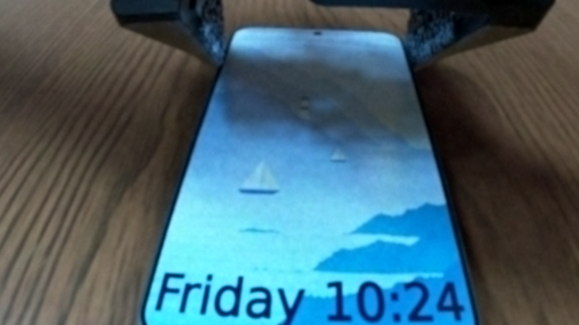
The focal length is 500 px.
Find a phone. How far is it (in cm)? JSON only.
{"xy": [267, 265], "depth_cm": 11.3}
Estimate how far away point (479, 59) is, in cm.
22.1
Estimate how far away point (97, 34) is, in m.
0.24
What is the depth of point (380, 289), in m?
0.11
